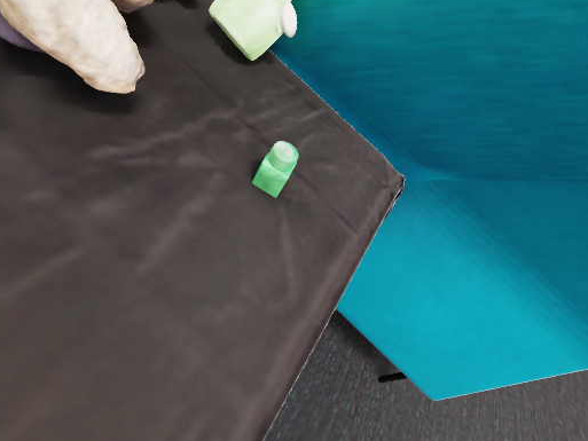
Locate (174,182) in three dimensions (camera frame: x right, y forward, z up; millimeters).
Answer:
(-109, 224, 37)

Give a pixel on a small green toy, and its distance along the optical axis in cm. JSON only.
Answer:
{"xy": [271, 168], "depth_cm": 23.5}

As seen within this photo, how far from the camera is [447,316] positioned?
52.7 cm

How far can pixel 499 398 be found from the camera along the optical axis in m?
0.996

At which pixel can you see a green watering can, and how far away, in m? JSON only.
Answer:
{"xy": [238, 6], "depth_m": 0.308}

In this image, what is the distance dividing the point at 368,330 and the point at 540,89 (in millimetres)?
585

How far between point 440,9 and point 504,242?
14.24 inches

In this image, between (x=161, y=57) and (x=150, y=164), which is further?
(x=161, y=57)

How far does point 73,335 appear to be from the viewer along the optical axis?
153mm

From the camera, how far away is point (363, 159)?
37.5cm

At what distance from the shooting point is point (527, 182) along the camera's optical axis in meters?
0.314

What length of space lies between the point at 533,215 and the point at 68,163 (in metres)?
0.545

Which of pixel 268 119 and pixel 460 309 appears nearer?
pixel 268 119

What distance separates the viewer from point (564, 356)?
1.502ft

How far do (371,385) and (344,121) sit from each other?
817mm

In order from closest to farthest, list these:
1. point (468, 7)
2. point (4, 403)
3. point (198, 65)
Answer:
point (4, 403) → point (468, 7) → point (198, 65)

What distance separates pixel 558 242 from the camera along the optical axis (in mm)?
341

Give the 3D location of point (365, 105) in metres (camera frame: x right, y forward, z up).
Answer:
(0.120, 0.393, 0.196)

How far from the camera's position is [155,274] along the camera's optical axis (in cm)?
18.5
